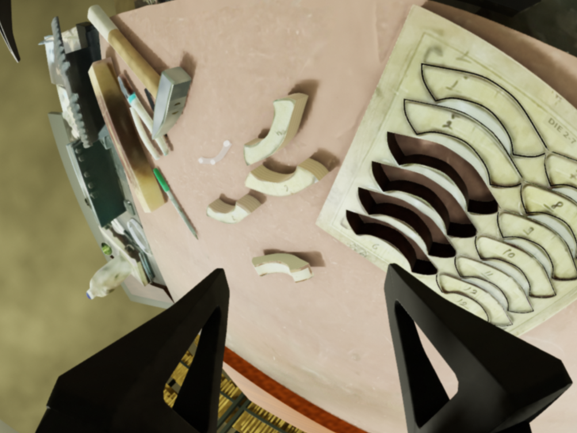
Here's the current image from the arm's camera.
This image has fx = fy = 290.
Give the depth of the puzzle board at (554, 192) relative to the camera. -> 5.2 in
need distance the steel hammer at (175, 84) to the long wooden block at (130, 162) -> 8.7 in
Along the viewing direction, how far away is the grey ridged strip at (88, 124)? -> 19.2 in
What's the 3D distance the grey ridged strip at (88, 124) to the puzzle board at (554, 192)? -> 28.5 in
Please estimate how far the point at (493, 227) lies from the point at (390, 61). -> 5.5 in
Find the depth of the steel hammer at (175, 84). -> 11.1 in
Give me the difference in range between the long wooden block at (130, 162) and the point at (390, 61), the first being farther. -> 11.0 in
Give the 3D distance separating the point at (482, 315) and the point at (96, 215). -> 34.3 in
